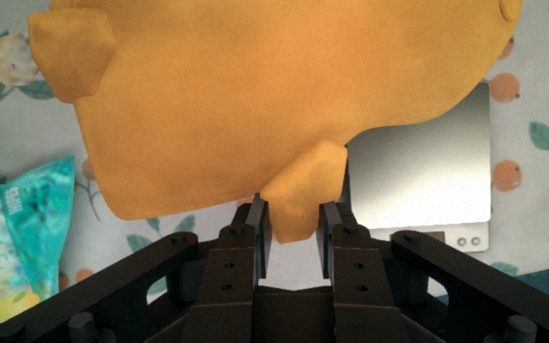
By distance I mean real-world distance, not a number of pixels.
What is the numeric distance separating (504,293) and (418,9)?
0.338 ft

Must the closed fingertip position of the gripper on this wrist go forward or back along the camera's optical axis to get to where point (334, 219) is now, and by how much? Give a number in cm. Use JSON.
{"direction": "back", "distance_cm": 2.9}

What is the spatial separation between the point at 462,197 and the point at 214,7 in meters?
0.211

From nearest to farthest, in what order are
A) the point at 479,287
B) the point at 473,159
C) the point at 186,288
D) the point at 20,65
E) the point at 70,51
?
1. the point at 479,287
2. the point at 186,288
3. the point at 70,51
4. the point at 20,65
5. the point at 473,159

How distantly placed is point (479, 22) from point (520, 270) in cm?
22.2

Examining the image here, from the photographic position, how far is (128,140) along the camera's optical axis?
0.470ft

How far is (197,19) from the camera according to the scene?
5.14 inches

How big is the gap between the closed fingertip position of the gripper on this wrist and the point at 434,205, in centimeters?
14.2

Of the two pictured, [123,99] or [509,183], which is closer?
[123,99]

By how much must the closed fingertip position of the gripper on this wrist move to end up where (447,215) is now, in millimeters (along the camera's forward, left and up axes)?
(95, -115, -11)

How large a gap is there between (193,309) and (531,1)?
30.0 cm

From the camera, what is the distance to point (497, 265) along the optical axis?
0.887ft

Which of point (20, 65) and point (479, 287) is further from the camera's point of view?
point (20, 65)

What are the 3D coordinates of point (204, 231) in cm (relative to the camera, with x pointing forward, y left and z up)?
(27.7, 5.5, -4.8)

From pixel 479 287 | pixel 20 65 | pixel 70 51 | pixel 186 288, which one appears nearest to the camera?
pixel 479 287

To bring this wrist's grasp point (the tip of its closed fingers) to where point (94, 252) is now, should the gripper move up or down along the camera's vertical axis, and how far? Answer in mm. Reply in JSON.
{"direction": "down", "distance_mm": 45}

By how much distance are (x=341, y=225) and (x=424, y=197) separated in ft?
0.508

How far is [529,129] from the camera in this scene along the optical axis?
10.07 inches

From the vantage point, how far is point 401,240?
0.107 meters

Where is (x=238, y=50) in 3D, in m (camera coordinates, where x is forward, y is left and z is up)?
(0.132, 0.014, 0.046)

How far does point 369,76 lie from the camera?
0.140 meters

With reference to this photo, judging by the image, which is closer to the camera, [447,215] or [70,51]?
[70,51]

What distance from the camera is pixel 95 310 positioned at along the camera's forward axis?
0.271 feet

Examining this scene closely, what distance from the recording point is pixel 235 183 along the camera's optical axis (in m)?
0.154

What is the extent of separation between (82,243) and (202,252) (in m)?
0.216

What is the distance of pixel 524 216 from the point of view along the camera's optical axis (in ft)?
0.868

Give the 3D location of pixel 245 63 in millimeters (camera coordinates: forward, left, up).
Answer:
(133, 11, 41)
